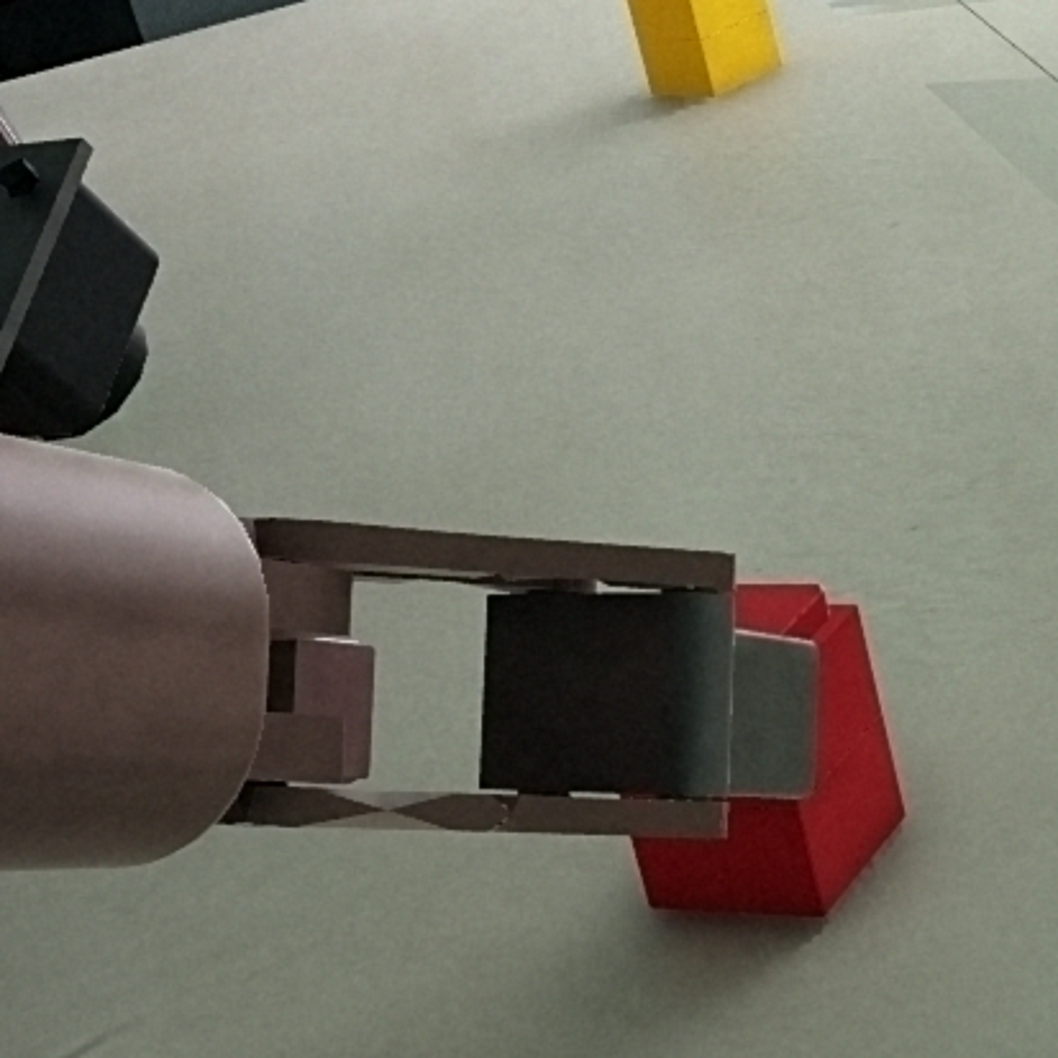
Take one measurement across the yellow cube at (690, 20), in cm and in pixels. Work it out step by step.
Real size: about 4.5 cm
Endpoints: (635, 34), (768, 1)
Apparent size = sqrt((768 - 635)^2 + (34 - 1)^2) = 137 px
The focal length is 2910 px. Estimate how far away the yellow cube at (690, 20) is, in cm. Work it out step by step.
Depth = focal length * real size / apparent size = 2910 * 4.5 / 137 = 95.6 cm
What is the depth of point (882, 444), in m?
0.627
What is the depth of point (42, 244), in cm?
29.8
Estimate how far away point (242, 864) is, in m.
0.512
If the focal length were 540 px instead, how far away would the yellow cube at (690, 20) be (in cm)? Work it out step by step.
Depth = focal length * real size / apparent size = 540 * 4.5 / 137 = 17.7 cm
